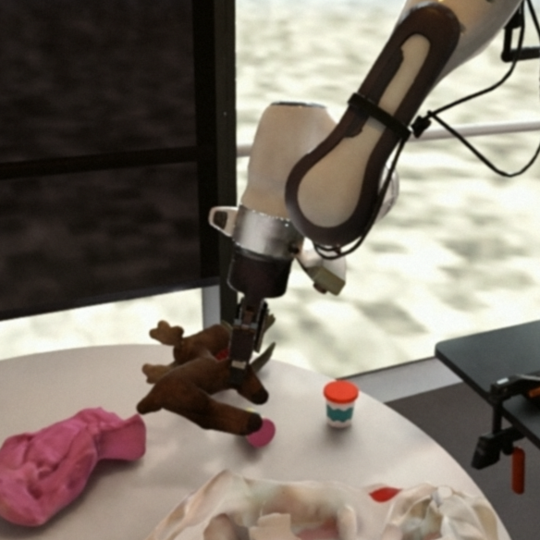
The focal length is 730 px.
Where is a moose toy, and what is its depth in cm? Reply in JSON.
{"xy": [192, 373], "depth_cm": 89.9}
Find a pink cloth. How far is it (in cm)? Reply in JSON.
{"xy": [22, 463], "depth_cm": 90.2}
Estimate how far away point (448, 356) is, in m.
1.129
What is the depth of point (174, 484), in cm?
94.8
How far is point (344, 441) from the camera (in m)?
1.044
